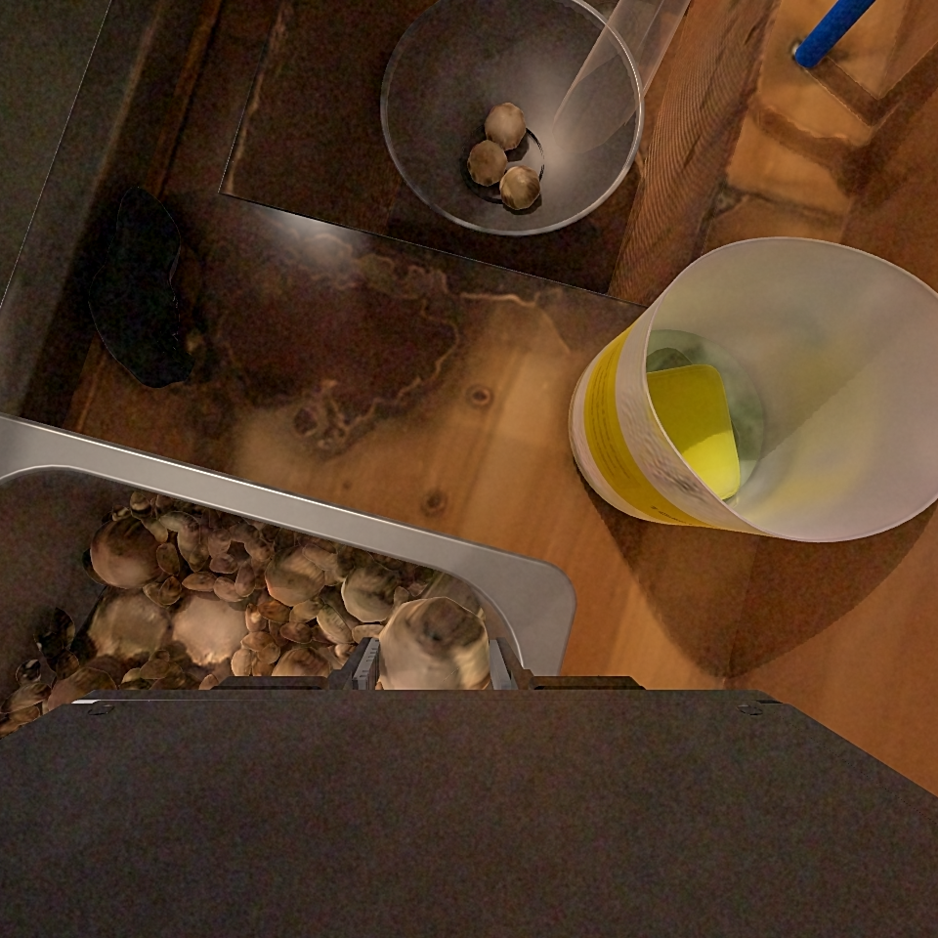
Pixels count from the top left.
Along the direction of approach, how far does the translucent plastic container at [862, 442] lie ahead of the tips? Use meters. Roughly 0.091 m.
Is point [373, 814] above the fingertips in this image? No.
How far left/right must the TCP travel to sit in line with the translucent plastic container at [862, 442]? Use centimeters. 24.2 cm right, approximately.
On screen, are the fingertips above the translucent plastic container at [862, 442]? No.
